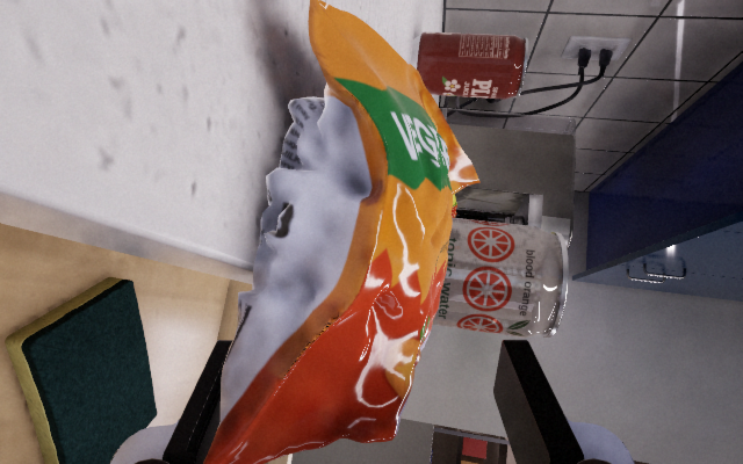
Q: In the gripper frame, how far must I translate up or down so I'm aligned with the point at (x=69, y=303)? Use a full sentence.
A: The up/down move of the end effector in its own frame that lines it up with the point at (x=69, y=303) is 4.8 cm down.
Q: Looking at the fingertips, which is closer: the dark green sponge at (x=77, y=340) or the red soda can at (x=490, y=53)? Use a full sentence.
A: Considering the dark green sponge and the red soda can at (x=490, y=53), the one nearest the gripper tips turns out to be the dark green sponge.
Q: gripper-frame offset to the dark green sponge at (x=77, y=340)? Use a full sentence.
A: In the end effector's own frame, reaching the dark green sponge at (x=77, y=340) takes a move of 15.6 cm left, 6.1 cm down and 7.3 cm forward.
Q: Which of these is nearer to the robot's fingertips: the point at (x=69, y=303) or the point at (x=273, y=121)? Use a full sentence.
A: Measured against the point at (x=69, y=303) and the point at (x=273, y=121), the gripper tips sit closer to the point at (x=273, y=121).
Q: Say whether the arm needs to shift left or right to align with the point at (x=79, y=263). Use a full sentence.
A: Relative to the end effector, the point at (x=79, y=263) falls on the left.
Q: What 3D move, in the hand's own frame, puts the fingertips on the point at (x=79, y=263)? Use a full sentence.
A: Using the gripper's own axes, the move from the fingertips to the point at (x=79, y=263) is 16.5 cm left, 3.3 cm down and 10.5 cm forward.
